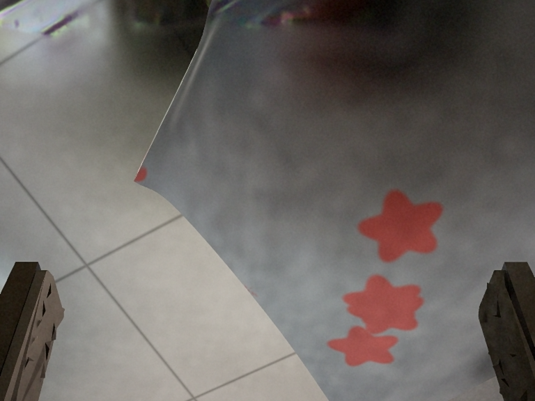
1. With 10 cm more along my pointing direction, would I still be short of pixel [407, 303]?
Yep.
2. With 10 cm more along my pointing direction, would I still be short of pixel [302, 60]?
Yep.
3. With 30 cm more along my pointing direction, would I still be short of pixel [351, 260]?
Nope.
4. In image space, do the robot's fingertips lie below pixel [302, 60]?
Yep.
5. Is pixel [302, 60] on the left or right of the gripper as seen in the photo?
Right.
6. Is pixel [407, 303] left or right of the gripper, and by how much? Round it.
Right by 9 cm.
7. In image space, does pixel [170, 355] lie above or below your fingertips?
Below.
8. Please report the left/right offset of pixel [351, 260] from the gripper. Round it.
Right by 5 cm.
